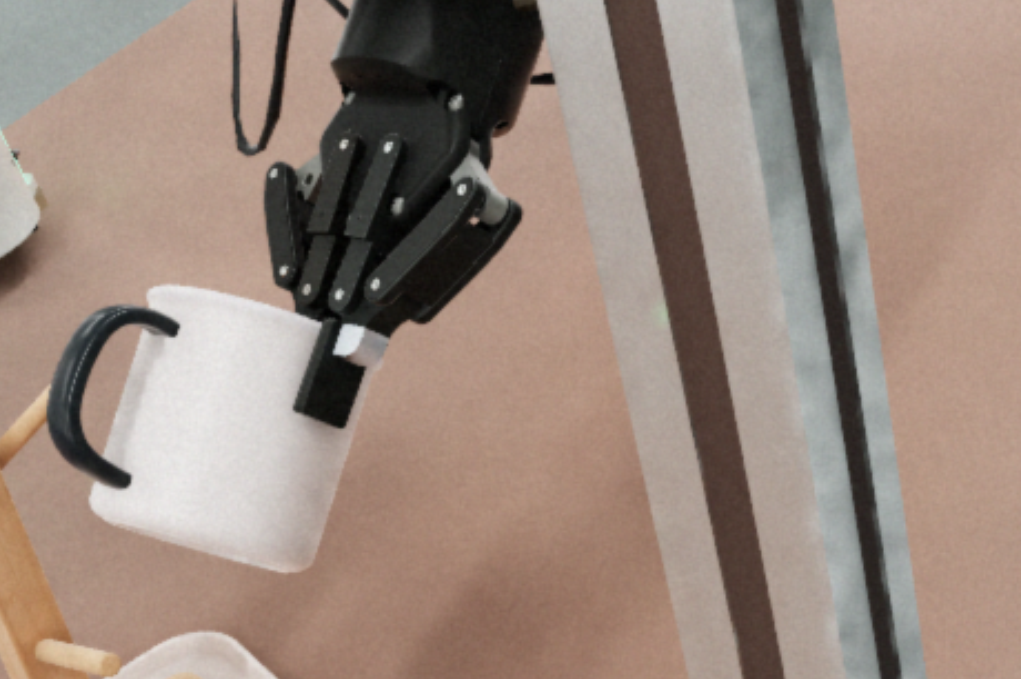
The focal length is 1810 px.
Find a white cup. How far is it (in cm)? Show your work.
Location: (185, 407)
Endpoints: (55, 369), (343, 465)
Size in pixels = sqrt((343 - 55)**2 + (465 - 369)**2) = 304 px
Real size ~ 11.3 cm
Distance = focal length * real size / size in pixels = 1810 * 11.3 / 304 = 67.3 cm
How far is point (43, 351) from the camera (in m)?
1.313
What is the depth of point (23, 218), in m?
1.402
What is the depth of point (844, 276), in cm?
35.3
